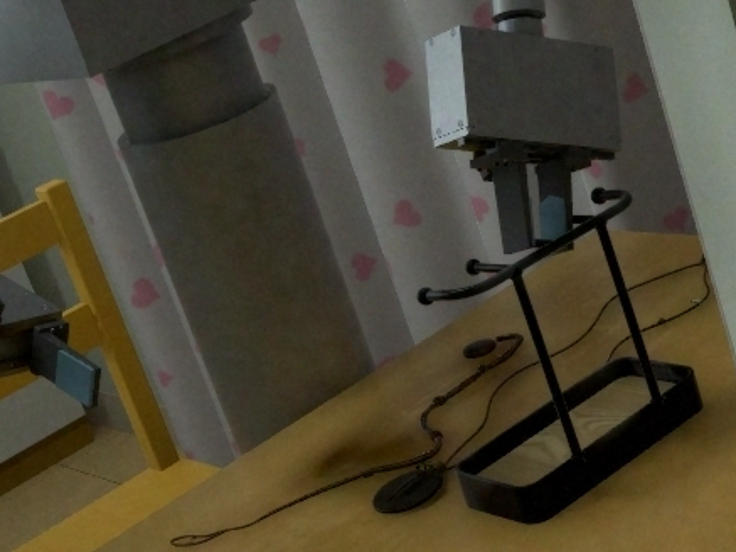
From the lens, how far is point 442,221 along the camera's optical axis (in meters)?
2.419

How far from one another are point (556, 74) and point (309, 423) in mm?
469

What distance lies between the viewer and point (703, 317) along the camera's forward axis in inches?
63.96

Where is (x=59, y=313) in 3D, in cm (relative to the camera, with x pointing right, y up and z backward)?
(-22.6, -2.8, -136.7)

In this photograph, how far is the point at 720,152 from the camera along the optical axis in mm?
850

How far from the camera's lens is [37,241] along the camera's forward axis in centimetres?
242.0

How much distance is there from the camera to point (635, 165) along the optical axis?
2037 millimetres

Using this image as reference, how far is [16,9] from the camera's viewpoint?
1.602 m

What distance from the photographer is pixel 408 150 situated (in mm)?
2384

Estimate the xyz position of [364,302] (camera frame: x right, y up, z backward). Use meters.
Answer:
(-0.004, -0.037, -2.603)

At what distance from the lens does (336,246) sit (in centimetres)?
257.3

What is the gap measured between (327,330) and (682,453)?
0.455m

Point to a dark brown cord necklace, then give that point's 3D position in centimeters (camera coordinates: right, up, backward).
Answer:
[472,347], at (9.8, -6.7, -171.6)

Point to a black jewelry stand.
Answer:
(635,396)
